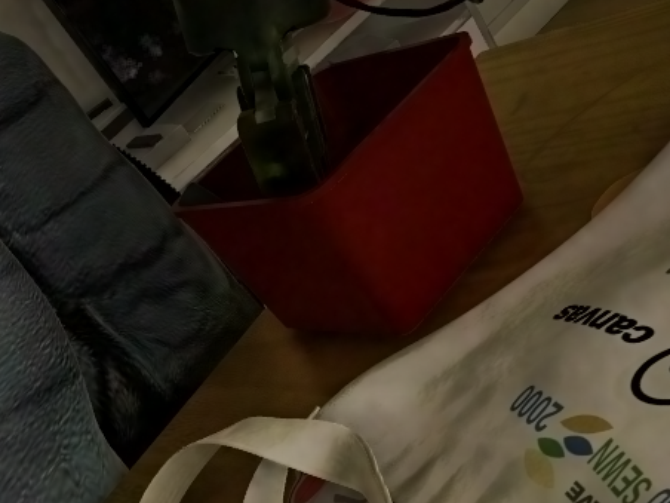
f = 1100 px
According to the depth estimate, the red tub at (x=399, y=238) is 0.53 metres from the camera.
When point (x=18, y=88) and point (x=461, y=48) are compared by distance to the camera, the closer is point (x=461, y=48).
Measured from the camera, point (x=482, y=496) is 0.39 metres away.
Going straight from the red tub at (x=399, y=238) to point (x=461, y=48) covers 0.10 metres.
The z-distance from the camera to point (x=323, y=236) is 0.51 metres.
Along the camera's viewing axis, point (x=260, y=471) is 0.47 metres out.
